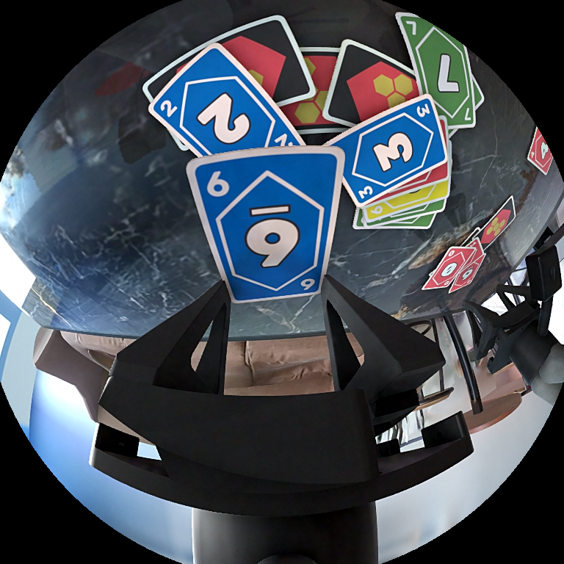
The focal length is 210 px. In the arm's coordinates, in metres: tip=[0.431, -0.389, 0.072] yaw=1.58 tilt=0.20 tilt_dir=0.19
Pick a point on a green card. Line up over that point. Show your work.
Green card: pixel (451, 123)
Going straight down, the gripper lands at: (271, 222)
Gap right in the image ≈ 0.125 m
Gap up in the image ≈ 0.102 m
Image right, in the arm's axes = (cos(yaw), sin(yaw)) = (cos(1.58), sin(1.58)) = (-0.009, 1.000)
Image up, in the arm's axes = (-sin(yaw), cos(yaw)) = (-1.000, -0.009)
Move = gap right × image right + gap up × image up = 0.125 × (-0.009, 1.000) + 0.102 × (-1.000, -0.009) = (-0.103, 0.124) m
New position = tip + move = (0.431, -0.389) + (-0.103, 0.124) = (0.328, -0.265) m
Length of the move = √((-0.103)² + 0.124²) = 0.161 m
Lined up to begin with (within 0.02 m)? 0.161 ≥ 0.02, so no
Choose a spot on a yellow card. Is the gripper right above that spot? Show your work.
Yellow card: pixel (443, 189)
Going straight down, the gripper lands at: (271, 222)
Gap right in the image ≈ 0.141 m
Gap up in the image ≈ 0.047 m
Image right, in the arm's axes = (cos(yaw), sin(yaw)) = (cos(1.58), sin(1.58)) = (-0.009, 1.000)
Image up, in the arm's axes = (-sin(yaw), cos(yaw)) = (-1.000, -0.009)
Move = gap right × image right + gap up × image up = 0.141 × (-0.009, 1.000) + 0.047 × (-1.000, -0.009) = (-0.048, 0.141) m
New position = tip + move = (0.431, -0.389) + (-0.048, 0.141) = (0.383, -0.248) m
Length of the move = √((-0.048)² + 0.141²) = 0.149 m
Lined up (within 0.02 m)? 0.149 ≥ 0.02, so no
